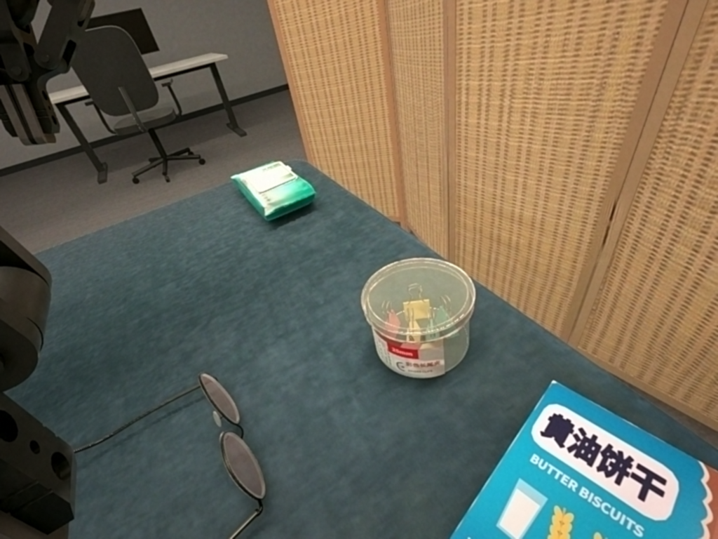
is the point at (615, 537) behind the eyeglasses near (234, 446) depth-wise
Yes or no? -> no
Which one is closer up, the point at (259, 227) or the point at (563, 413)? Reply in plain English. -> The point at (563, 413) is the nearer one.
Looking at this photo, what's the depth of the point at (617, 146)? Reply in plain English. -> Somewhere near 29.7 in.
Tell me if the point at (652, 480) is beyond 20 in from the camera. Yes or no? -> no
When you look at this photo, can you tell me which of the two, the point at (179, 399) or the point at (506, 104), is positioned farther away from the camera that took it? Reply in plain English. -> The point at (506, 104) is deeper.
I need the actual distance from the eyeglasses near (234, 446) to the point at (615, 537), not the on-screen one. Reply in plain English. -> Looks like 9.2 in.
